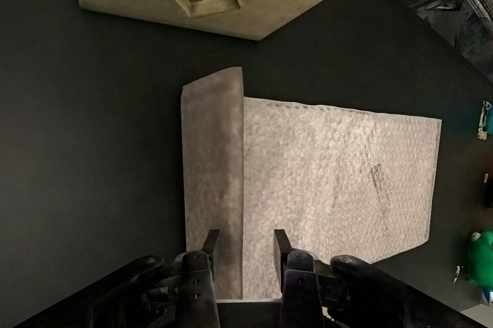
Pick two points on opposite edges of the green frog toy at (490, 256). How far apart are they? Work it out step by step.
True size ≈ 12.8 cm
Edges: (490, 229), (490, 291)
Apparent size = 291 - 229 = 62 px
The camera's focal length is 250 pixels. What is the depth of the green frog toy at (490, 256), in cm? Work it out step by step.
Distance from the camera = focal length * true size / apparent size = 250 * 12.8 / 62 = 51.6 cm
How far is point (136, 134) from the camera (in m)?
0.192
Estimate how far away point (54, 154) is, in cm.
16.9
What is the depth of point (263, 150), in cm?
24.6
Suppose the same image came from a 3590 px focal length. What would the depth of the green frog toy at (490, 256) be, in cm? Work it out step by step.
Distance from the camera = focal length * true size / apparent size = 3590 * 12.8 / 62 = 741.2 cm
